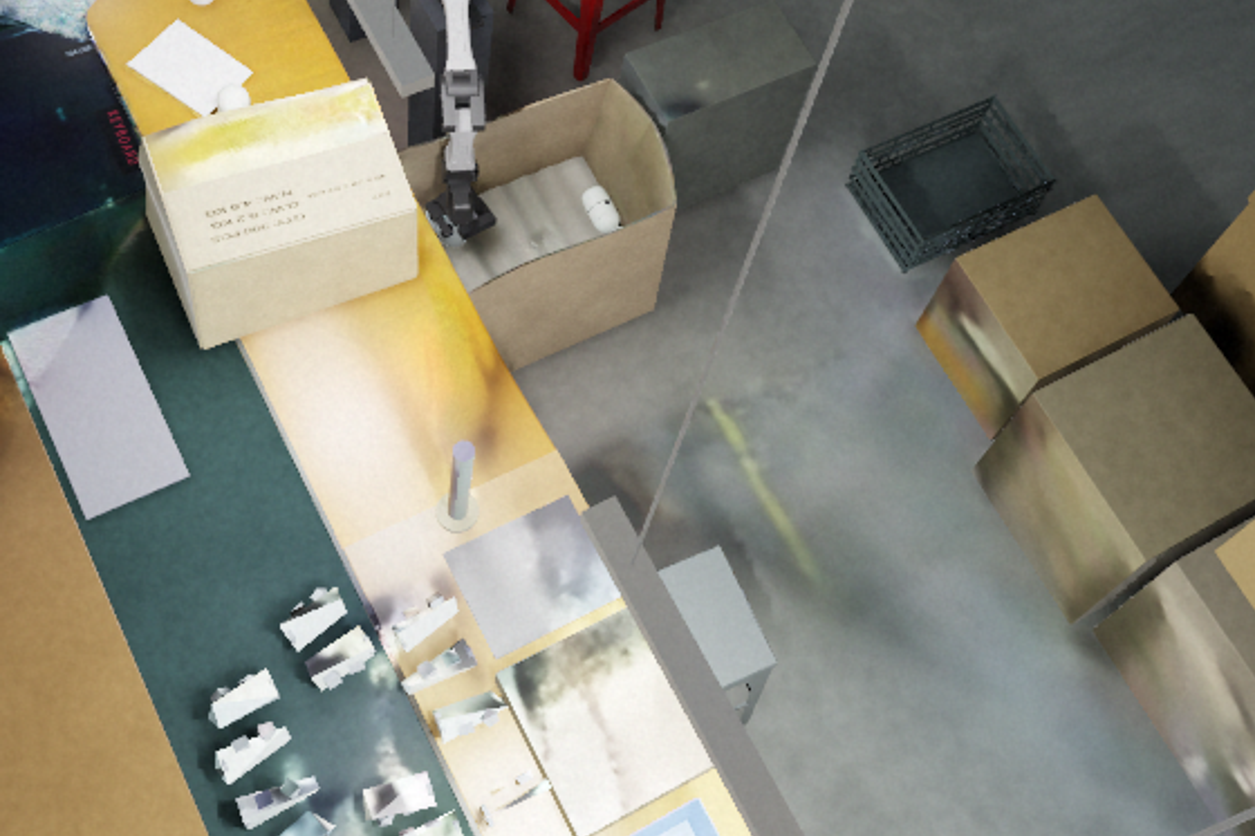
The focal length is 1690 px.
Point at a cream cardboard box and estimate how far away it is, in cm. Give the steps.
Position in the image: (281, 216)
Opposite edges: (159, 248), (400, 165)
Size in the image = √((400 - 159)² + (248 - 165)²) = 255 px
True size ≈ 52.5 cm
Depth = focal length · true size / size in the image = 1690 · 52.5 / 255 = 347.9 cm
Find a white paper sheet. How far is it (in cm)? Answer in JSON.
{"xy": [173, 61], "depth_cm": 364.0}
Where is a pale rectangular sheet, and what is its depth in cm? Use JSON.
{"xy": [101, 373], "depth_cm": 328.7}
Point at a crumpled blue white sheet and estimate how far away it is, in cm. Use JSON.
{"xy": [57, 5], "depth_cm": 365.2}
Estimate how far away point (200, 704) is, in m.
3.03
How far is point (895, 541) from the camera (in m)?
4.14
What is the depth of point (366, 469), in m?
3.28
